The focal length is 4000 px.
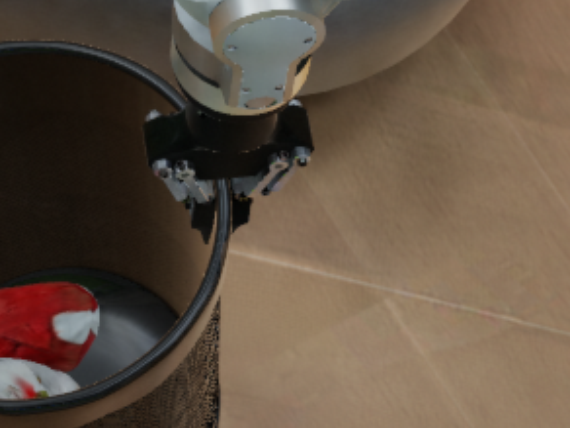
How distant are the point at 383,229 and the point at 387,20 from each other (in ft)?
0.677

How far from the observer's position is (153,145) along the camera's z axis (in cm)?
218.9

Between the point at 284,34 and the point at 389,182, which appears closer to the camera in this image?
the point at 284,34

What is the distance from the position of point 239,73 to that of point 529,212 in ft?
2.254

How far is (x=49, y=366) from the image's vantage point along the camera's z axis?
245.3cm

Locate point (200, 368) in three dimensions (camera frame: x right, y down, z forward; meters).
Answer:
(-0.049, 0.089, 2.310)

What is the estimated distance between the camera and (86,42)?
253.5 cm

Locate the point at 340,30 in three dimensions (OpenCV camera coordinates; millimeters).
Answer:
(35, -115, 2503)

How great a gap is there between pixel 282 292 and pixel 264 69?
0.629 metres

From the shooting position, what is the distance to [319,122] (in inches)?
105.89

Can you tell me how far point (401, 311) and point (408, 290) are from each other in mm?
16

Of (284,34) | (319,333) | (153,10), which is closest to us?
(284,34)

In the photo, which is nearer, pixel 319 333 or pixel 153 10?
pixel 153 10

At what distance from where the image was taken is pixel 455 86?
271.3cm

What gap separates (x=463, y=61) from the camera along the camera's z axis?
8.922ft

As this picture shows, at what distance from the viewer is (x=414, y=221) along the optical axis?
2677mm

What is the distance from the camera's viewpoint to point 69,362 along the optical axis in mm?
2458

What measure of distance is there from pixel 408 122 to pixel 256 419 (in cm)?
23.6

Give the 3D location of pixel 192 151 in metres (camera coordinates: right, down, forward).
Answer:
(-0.051, -0.034, 2.186)

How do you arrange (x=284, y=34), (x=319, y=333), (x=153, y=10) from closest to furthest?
(x=284, y=34)
(x=153, y=10)
(x=319, y=333)

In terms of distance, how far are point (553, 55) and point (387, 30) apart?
234 millimetres

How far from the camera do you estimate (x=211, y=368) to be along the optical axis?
92.55 inches
